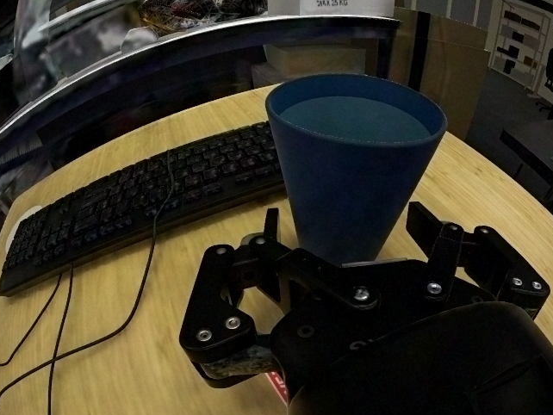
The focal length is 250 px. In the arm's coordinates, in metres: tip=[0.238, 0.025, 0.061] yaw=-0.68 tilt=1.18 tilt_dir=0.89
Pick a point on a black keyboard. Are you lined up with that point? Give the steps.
Black keyboard: at (231, 171)
Spot straight below the gripper: (338, 241)
Gap right in the picture ≈ -0.091 m
Gap up in the picture ≈ 0.072 m
Picture right, in the arm's axes = (cos(yaw), sin(yaw)) = (cos(-0.68), sin(-0.68)) = (0.778, -0.629)
Picture up, in the arm's axes = (-sin(yaw), cos(yaw)) = (0.629, 0.778)
Move = gap right · picture right + gap up · picture up = -0.091 · (0.778, -0.629) + 0.072 · (0.629, 0.778) = (-0.026, 0.113) m
Target = tip + move = (0.238, 0.025) + (-0.026, 0.113) = (0.212, 0.138) m
Distance to move = √((-0.026)² + 0.113²) = 0.116 m
Lined up (within 0.02 m)? 0.116 ≥ 0.02, so no
